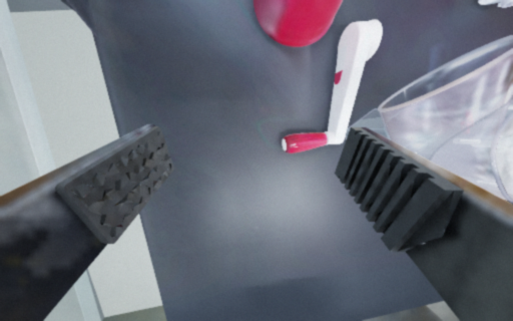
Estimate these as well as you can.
How far do the fingertips need to slide left or right to match up with the spot at (378, 43)?
Answer:
145 mm right.
distance from camera to the spot at (372, 32)?
Answer:
It's about 179 mm away.
you're the gripper. is the spot at (379, 28) less than 600 mm from your fingertips?
Answer:
yes
